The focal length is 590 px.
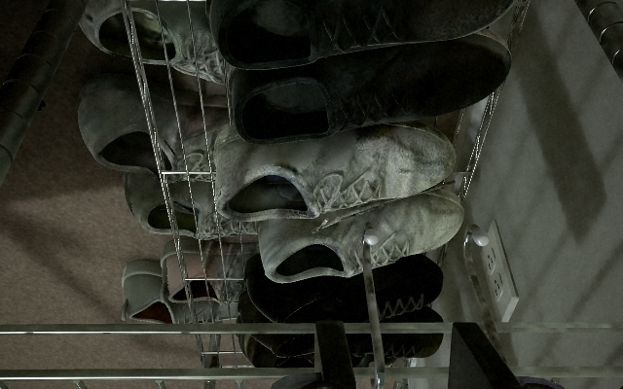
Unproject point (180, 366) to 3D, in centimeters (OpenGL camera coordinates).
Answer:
(-32.6, -42.7, -147.5)

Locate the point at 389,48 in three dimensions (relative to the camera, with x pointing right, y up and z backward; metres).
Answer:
(0.077, 0.144, -0.583)

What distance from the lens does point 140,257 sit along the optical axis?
3.731 ft

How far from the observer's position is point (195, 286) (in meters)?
1.124

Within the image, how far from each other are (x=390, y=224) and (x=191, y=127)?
0.300 meters

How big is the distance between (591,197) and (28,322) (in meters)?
1.211

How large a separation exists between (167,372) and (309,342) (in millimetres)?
750

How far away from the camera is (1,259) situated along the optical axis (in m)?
1.135

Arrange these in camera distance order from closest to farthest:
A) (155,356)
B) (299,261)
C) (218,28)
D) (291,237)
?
(218,28) → (291,237) → (299,261) → (155,356)

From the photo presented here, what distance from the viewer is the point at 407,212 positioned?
0.744 metres

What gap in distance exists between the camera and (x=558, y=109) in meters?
0.570

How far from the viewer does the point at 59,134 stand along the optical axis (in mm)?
903

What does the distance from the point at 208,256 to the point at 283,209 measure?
0.417 m

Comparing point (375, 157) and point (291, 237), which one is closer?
point (375, 157)

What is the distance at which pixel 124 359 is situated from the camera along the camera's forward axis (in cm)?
144.4

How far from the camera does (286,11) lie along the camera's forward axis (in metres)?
0.553

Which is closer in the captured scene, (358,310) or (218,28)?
(218,28)
